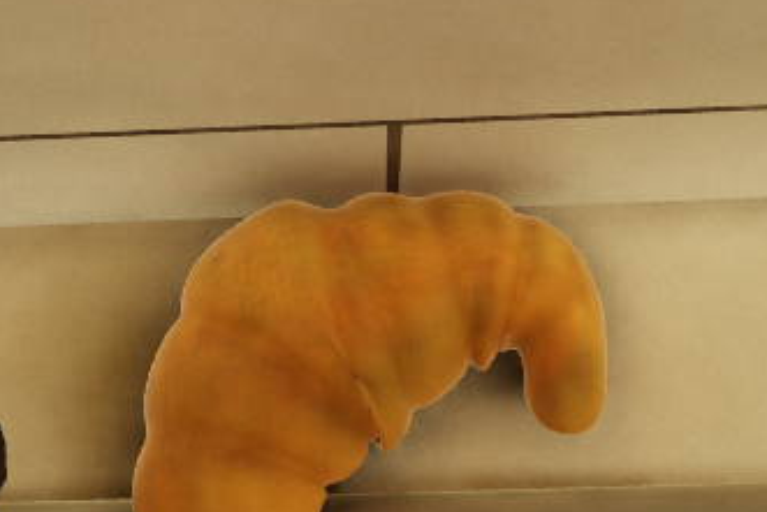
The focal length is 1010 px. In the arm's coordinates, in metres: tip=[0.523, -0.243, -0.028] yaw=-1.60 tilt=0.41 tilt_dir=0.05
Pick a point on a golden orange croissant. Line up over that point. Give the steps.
Golden orange croissant: at (346, 304)
Spot straight below the gripper: (423, 503)
Gap right in the picture: about -0.009 m
Gap up in the picture: about 0.021 m
Picture right, in the arm's axes = (cos(yaw), sin(yaw)) = (cos(-1.60), sin(-1.60)) = (-0.029, -1.000)
Picture up, in the arm's axes = (-sin(yaw), cos(yaw)) = (1.000, -0.029)
Move = gap right * picture right + gap up * picture up = -0.009 * (-0.029, -1.000) + 0.021 * (1.000, -0.029) = (0.021, 0.008) m
New position = tip + move = (0.523, -0.243) + (0.021, 0.008) = (0.544, -0.235) m
Distance to move = sqrt(0.021^2 + 0.008^2) = 0.022 m
Lined up already (within 0.02 m)? 0.022 >= 0.02, so no
